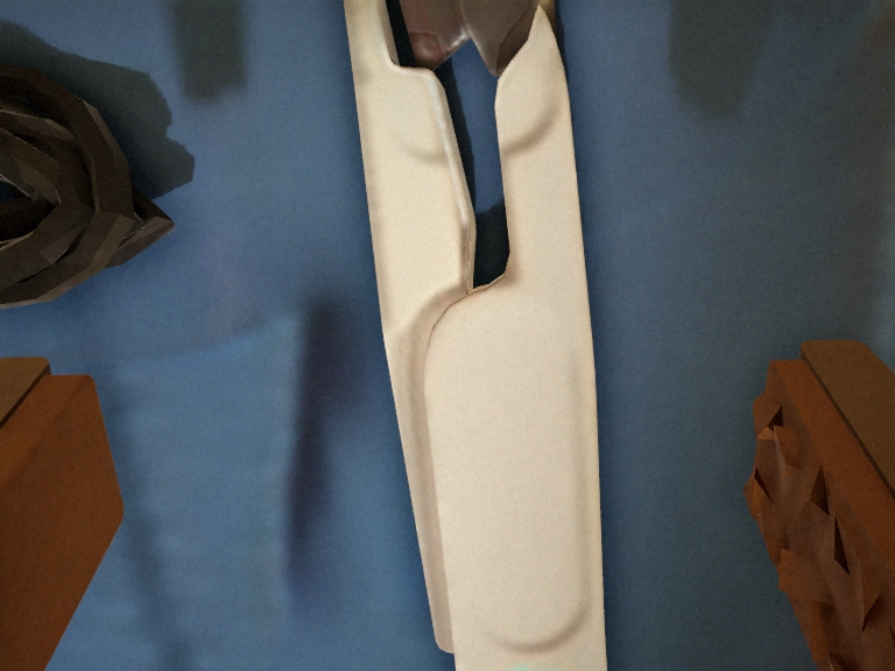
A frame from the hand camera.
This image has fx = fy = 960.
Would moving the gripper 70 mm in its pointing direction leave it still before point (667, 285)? No
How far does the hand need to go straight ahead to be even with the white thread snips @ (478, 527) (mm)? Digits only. 23
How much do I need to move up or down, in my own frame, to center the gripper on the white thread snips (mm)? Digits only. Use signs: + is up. -26
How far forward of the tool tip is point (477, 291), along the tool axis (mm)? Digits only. 32
